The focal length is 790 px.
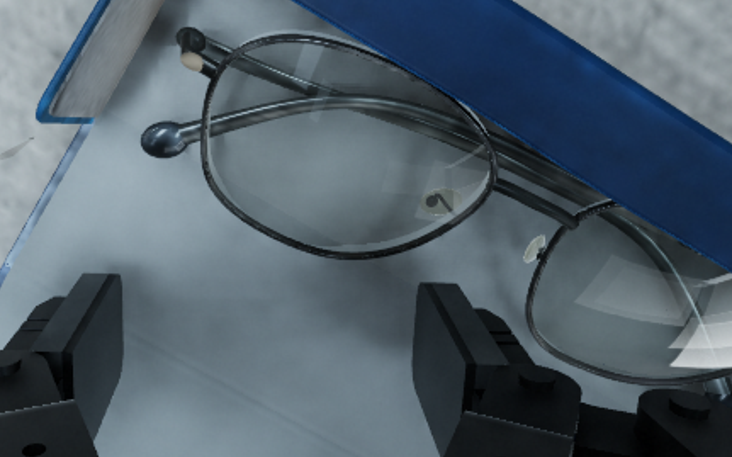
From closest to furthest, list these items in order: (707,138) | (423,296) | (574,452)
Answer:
1. (574,452)
2. (707,138)
3. (423,296)

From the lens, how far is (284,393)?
17.0cm

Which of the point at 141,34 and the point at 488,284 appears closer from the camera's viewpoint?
the point at 141,34

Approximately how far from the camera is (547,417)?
10.7 centimetres

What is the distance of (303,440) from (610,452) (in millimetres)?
80

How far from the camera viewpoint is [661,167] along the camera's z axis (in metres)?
0.131

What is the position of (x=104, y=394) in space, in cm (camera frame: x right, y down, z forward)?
(-4.7, 3.0, 13.8)

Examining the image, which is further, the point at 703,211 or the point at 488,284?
the point at 488,284

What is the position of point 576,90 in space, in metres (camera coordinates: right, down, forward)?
(0.032, -0.021, 0.126)

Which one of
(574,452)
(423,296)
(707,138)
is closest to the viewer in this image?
(574,452)

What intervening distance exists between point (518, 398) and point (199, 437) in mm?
85

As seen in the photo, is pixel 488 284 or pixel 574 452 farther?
pixel 488 284

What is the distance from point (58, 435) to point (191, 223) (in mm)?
77

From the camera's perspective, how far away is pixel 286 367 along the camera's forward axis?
0.168 metres

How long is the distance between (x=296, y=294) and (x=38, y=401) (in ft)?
0.233

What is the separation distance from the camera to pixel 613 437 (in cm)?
11.3

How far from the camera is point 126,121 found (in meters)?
0.149

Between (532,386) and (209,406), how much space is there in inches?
3.17

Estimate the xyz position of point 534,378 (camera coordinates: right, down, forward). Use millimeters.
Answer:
(23, 20, 114)

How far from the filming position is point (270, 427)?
0.171 metres

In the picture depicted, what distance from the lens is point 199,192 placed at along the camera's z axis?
15.5 centimetres

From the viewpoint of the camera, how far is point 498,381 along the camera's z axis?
0.378ft

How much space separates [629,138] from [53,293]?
4.42 inches
